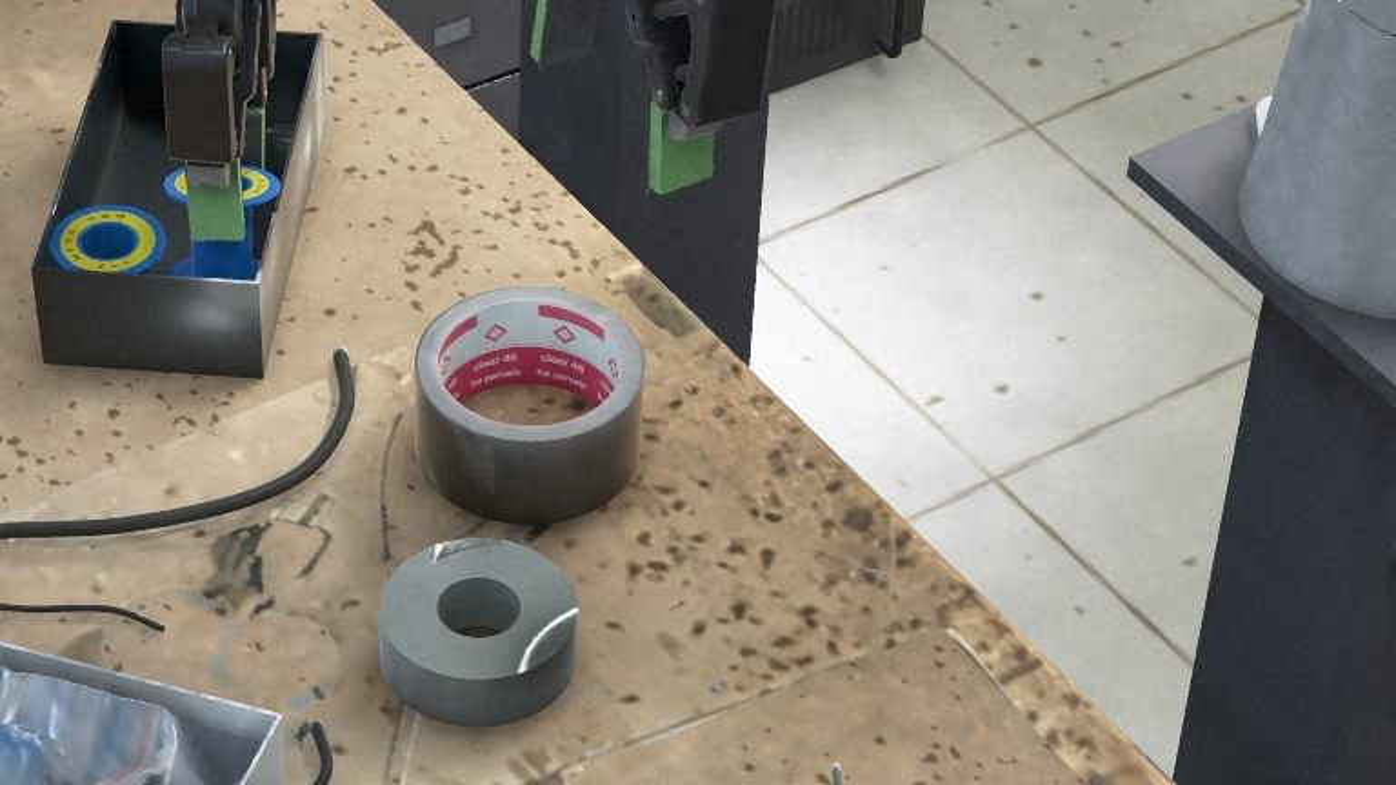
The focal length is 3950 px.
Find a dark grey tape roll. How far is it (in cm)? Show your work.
Location: (508, 662)
Opposite edges: (380, 632), (576, 632)
Apparent size = 576 - 380 = 196 px
Real size ≈ 7.8 cm
Depth = focal length * real size / apparent size = 3950 * 7.8 / 196 = 157.2 cm
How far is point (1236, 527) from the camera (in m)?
2.005
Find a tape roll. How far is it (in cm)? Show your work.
Location: (466, 451)
Opposite edges: (414, 406), (643, 406)
Apparent size = 643 - 414 = 229 px
Real size ≈ 9.6 cm
Depth = focal length * real size / apparent size = 3950 * 9.6 / 229 = 165.6 cm
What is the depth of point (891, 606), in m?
1.644
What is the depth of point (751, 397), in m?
1.736
